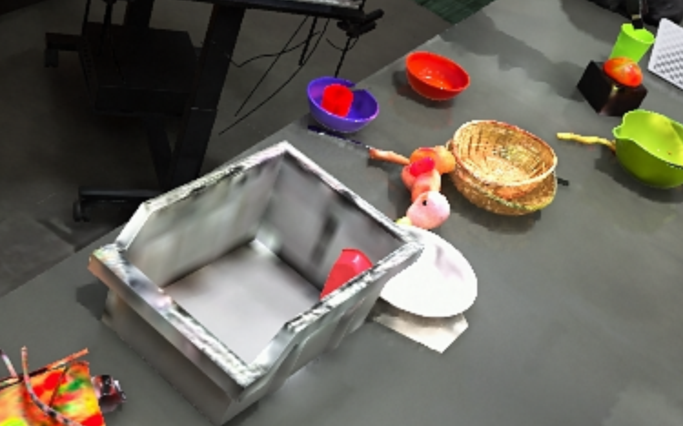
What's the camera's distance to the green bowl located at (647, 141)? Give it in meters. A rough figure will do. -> 2.1 m
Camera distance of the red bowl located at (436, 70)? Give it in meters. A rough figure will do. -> 2.1 m
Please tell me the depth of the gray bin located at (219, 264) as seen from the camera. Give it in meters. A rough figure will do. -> 1.4 m
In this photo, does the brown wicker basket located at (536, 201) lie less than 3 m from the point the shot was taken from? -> yes
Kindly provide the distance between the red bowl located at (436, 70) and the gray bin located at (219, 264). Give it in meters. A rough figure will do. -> 0.8 m
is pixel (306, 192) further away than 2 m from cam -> no
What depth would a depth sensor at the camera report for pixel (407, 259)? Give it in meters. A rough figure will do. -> 1.3 m
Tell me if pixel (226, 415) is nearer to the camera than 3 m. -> yes
